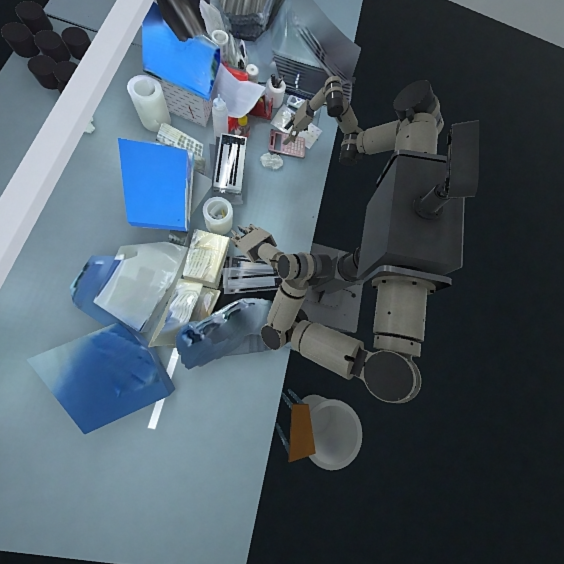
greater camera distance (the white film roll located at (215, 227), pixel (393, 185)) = white film roll located at (215, 227)
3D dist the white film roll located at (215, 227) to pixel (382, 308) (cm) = 66.7
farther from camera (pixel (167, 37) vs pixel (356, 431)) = pixel (356, 431)
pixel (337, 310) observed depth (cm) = 159.5
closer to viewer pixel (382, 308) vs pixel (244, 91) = pixel (382, 308)
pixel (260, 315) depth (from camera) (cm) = 91.1
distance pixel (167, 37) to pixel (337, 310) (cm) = 154.1
